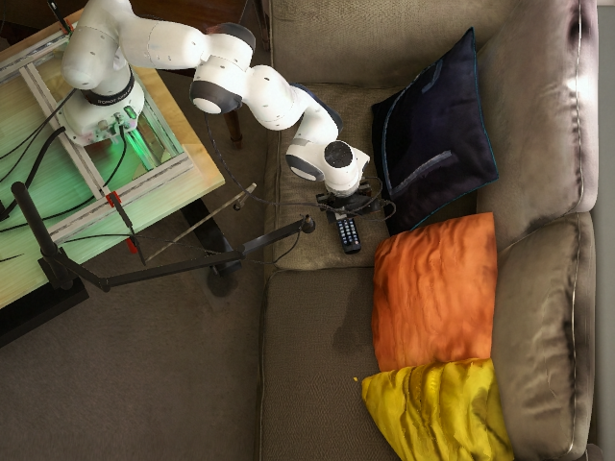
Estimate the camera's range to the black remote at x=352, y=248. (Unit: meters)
Roughly 4.67 meters.
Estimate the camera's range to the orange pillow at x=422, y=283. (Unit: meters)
Roughly 4.49 meters.
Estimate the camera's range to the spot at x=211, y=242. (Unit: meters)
Roughly 5.06 meters.
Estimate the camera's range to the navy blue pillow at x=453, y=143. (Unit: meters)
Roughly 4.47 meters.
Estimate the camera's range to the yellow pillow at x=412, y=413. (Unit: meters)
Roughly 4.36 meters.
